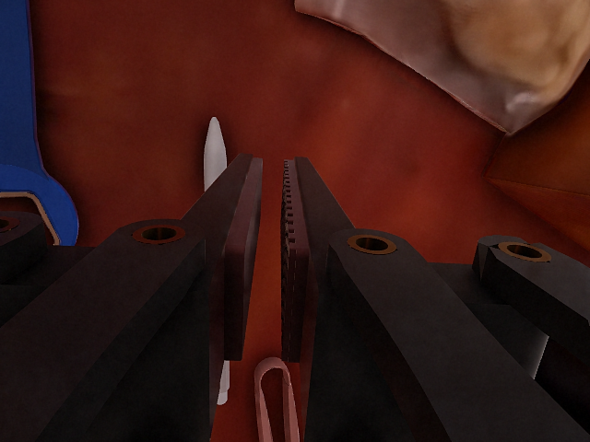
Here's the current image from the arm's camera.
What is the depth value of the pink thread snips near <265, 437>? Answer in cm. Looks like 21.2 centimeters.
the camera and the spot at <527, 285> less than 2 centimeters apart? no
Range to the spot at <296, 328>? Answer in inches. I'd estimate 2.5 inches.
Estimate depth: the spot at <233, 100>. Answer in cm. I'd say 17.6 centimeters.
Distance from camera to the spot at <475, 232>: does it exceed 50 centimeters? no
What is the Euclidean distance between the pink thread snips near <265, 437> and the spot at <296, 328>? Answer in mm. I'd say 179 millimeters.
